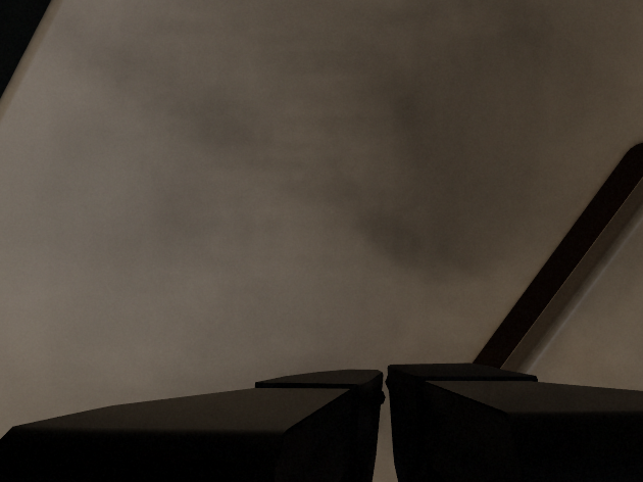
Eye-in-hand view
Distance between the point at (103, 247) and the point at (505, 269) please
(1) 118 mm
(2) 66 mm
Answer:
2
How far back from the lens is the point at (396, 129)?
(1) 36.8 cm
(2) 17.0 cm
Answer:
2
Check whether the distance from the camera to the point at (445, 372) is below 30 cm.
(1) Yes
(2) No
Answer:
1
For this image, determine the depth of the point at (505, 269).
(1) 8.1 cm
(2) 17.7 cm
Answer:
2
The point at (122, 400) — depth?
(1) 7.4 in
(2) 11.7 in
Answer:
1
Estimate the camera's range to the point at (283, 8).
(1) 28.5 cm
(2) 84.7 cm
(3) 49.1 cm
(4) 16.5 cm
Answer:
4
